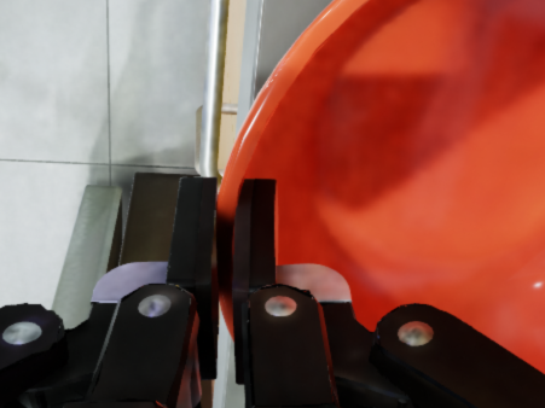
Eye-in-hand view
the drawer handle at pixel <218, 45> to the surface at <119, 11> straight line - 31 inches
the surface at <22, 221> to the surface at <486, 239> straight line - 43 inches
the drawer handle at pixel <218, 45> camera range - 11 inches
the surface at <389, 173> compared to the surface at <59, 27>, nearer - the surface at <389, 173>
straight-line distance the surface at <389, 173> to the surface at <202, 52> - 36 inches
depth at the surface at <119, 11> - 40 inches
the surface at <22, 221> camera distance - 47 inches
